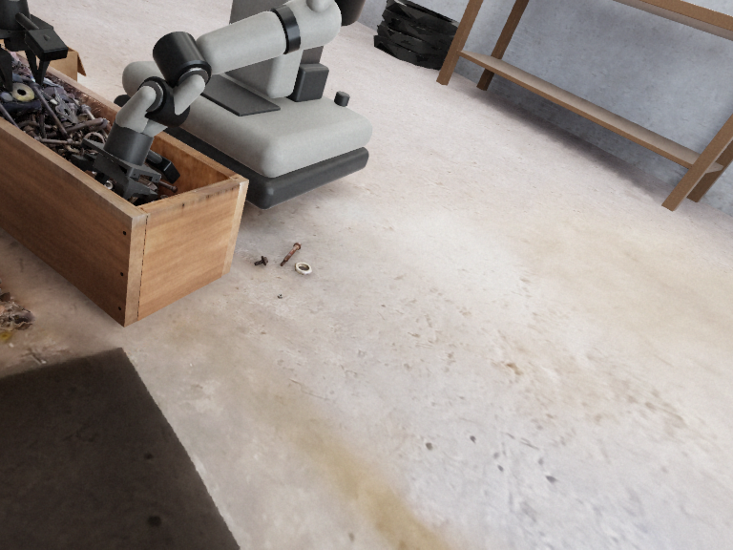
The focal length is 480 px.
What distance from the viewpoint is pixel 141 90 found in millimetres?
626

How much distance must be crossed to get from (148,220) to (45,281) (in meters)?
0.239

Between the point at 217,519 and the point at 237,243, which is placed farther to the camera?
the point at 237,243

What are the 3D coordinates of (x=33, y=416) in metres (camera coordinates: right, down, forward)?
(-0.395, 0.168, 0.550)

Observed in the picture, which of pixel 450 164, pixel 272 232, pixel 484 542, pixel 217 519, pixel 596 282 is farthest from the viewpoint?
pixel 450 164

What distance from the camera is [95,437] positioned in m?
0.559

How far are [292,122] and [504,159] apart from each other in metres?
1.396

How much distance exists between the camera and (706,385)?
1192 mm

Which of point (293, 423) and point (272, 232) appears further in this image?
point (272, 232)

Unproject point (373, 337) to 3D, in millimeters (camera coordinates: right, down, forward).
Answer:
(13, 118, 907)

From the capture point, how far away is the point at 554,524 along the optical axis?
71.5cm

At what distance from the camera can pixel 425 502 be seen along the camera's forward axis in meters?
0.665

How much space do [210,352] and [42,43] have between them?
0.522m

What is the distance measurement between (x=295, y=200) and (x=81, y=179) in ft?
2.077

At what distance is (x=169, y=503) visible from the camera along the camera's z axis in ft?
1.751

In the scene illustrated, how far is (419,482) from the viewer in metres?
0.686

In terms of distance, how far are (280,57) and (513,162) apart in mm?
1451

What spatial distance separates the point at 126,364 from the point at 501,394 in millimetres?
642

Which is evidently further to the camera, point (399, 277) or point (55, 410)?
point (399, 277)

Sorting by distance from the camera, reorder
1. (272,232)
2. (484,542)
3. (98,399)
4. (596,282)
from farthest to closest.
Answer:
(596,282), (272,232), (484,542), (98,399)

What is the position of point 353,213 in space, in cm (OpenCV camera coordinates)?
(-3.5, -16.7, 129.9)

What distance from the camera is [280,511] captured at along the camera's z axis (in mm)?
577

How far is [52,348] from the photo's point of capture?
2.101 ft
